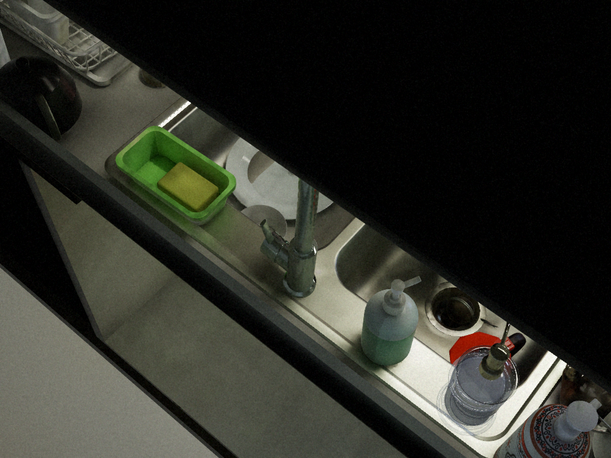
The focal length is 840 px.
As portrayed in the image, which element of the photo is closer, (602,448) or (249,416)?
(602,448)

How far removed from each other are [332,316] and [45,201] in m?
0.649

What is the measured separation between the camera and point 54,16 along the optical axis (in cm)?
153.3

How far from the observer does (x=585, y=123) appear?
555mm

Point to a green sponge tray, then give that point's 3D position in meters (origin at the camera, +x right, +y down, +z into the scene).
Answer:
(150, 163), at (-0.275, -0.117, 1.493)

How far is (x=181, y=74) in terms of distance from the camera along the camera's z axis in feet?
2.927

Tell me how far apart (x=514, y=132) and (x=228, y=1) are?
28.6 centimetres

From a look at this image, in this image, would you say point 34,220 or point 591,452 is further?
point 34,220

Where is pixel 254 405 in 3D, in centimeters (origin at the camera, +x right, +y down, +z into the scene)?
(-12.7, 44.1, 209.8)

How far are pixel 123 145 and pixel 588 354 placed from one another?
100.3 centimetres

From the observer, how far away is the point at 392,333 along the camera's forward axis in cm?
120.6

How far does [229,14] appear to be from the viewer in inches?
29.63

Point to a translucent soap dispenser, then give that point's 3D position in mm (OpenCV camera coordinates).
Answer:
(488,365), at (246, 183, 1132)

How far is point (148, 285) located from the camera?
7.215 ft

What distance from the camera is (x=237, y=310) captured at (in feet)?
4.242

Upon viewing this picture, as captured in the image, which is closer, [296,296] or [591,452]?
[591,452]

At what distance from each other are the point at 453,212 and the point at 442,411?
2.015 feet

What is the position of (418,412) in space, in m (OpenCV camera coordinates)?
(0.170, 0.276, 1.262)

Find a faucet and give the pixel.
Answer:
(302, 259)

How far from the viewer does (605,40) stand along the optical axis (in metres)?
0.500

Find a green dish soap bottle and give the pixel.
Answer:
[389, 336]

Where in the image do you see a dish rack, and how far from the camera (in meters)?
(61,48), 1.516 meters
